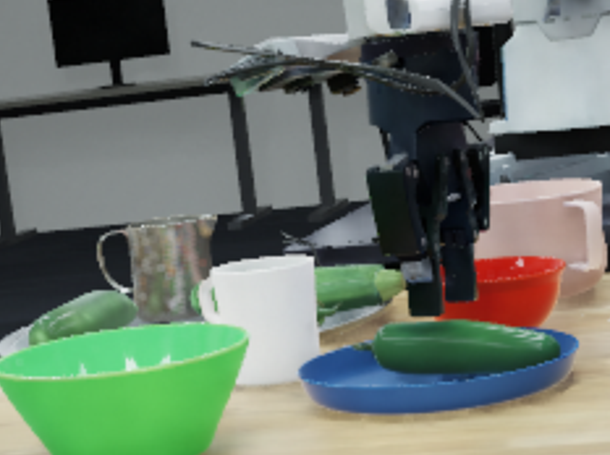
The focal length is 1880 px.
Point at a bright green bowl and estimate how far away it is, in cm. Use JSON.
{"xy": [129, 430], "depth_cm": 107.6}
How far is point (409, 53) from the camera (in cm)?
117.7
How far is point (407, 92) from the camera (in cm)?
118.3
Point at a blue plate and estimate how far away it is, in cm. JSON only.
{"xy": [359, 383], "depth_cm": 127.1}
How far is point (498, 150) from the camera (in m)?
1.843
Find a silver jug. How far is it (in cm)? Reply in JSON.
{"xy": [181, 239], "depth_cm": 162.3}
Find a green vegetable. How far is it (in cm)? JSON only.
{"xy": [448, 356], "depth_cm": 123.7}
